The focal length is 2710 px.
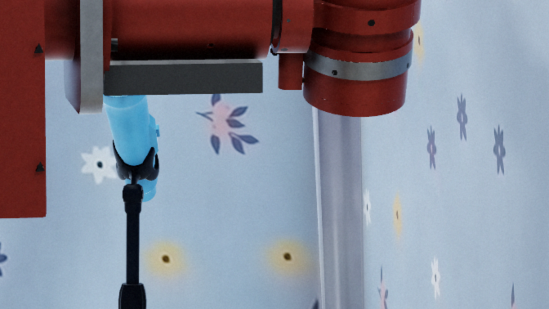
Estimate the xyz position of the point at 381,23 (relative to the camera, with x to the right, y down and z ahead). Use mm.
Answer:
(74, -90, 1868)

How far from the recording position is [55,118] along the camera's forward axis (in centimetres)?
261.2

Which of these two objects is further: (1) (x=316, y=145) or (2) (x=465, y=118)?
(1) (x=316, y=145)

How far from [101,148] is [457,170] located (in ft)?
1.71

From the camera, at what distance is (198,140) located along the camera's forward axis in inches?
103.96

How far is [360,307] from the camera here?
8.749ft

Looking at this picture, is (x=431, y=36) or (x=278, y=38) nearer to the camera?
(x=278, y=38)

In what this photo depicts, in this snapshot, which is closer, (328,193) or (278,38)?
(278,38)

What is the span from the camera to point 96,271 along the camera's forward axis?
8.640 ft

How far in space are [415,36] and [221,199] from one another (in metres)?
0.37

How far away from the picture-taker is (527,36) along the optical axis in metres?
1.96

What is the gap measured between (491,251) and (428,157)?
9.20 inches

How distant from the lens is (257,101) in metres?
2.65

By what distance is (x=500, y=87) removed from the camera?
6.723 ft

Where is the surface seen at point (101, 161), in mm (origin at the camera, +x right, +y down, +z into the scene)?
(-167, 7, 2624)

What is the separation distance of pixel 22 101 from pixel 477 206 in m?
0.49

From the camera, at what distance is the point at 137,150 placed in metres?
2.29

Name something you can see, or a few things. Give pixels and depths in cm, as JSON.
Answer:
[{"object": "blue microphone", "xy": [131, 127], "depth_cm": 225.5}]
